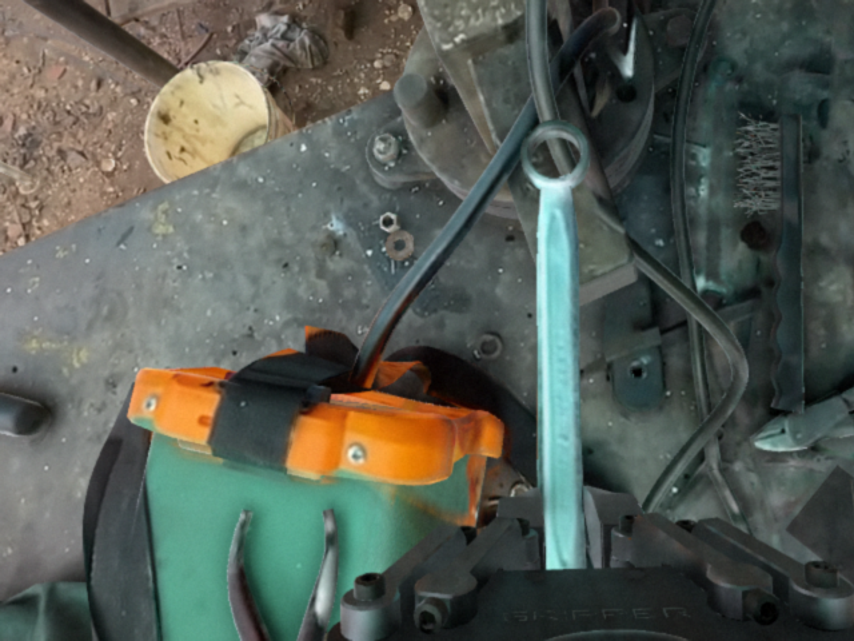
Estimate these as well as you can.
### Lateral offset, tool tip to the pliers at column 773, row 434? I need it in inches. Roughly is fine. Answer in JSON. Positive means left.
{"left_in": -6}

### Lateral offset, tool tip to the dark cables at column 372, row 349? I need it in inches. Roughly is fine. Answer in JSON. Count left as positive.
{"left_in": 3}

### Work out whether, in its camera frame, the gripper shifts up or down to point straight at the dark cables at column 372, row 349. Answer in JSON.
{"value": "up"}

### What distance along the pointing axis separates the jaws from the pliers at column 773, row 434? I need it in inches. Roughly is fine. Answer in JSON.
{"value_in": 8}

